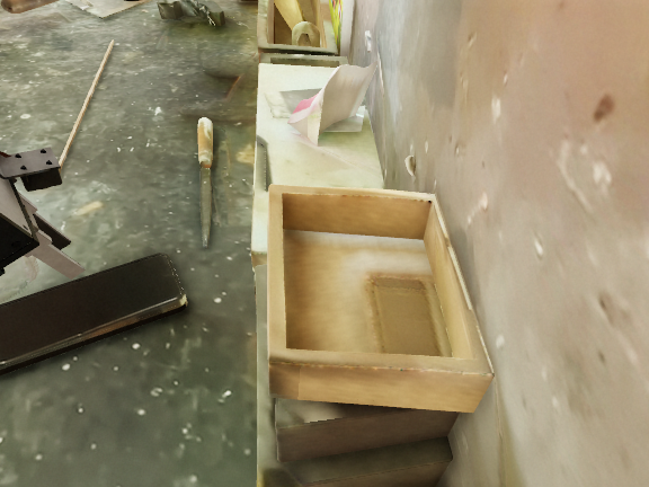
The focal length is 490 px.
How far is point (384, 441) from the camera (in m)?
0.278
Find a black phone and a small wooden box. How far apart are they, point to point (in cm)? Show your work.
Black phone: at (67, 327), depth ≈ 44.8 cm
Small wooden box: at (409, 312), depth ≈ 28.6 cm
Gap across the image ≈ 30.9 cm
Depth gap = 44.8 - 28.6 = 16.2 cm
Distance = sqrt(gap across the image^2 + depth gap^2) = sqrt(30.9^2 + 16.2^2) = 34.9 cm
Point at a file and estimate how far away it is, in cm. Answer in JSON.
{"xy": [205, 160], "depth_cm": 62.2}
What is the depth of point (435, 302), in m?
0.294
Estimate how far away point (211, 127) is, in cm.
67.0
